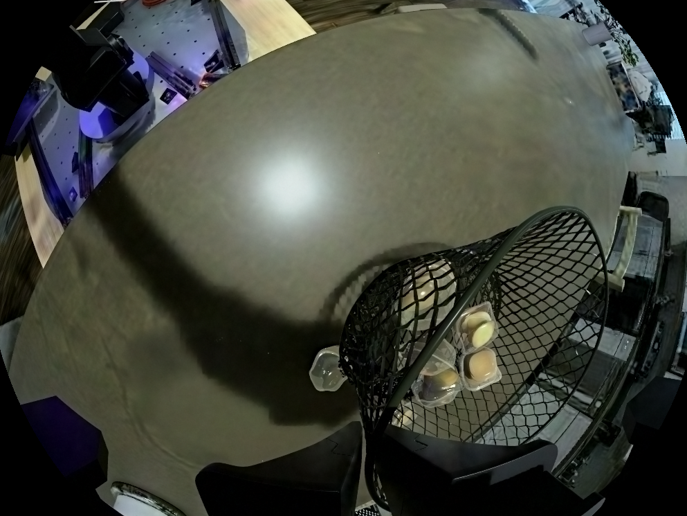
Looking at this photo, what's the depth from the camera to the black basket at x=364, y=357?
Depth: 4.8 inches.
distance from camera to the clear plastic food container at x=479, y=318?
It's about 6.6 inches away.
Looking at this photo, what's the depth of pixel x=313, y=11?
36.9 inches from the camera.
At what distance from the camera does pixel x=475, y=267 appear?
2.8 inches or so.
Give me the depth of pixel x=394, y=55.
8.4 inches or so.
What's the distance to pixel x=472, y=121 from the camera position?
Somewhere near 9.7 inches.
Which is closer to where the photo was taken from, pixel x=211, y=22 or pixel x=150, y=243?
Pretty sure it's pixel x=150, y=243.
